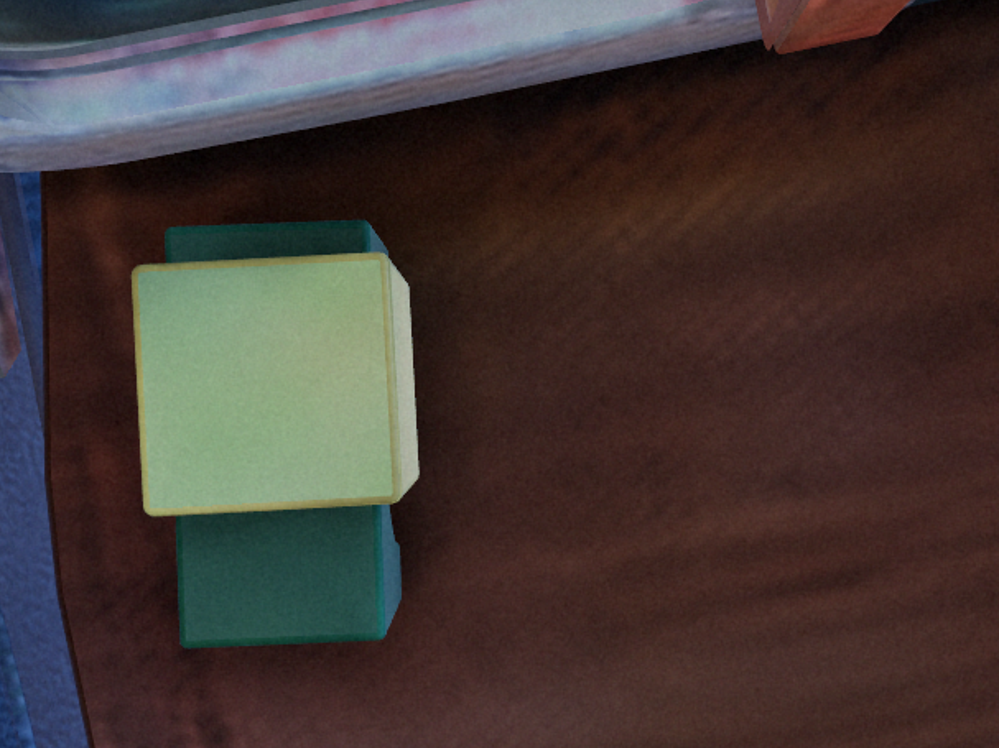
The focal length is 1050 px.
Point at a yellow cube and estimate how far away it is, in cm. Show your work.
Pixel: (224, 400)
Edges: (136, 391), (412, 376)
Span in pixels = sqrt((412 - 136)**2 + (391 - 376)**2) = 276 px
Real span ~ 3.3 cm
Depth = focal length * real span / span in pixels = 1050 * 3.3 / 276 = 12.6 cm
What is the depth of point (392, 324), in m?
0.120
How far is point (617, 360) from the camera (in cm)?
18.1
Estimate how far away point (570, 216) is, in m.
0.181
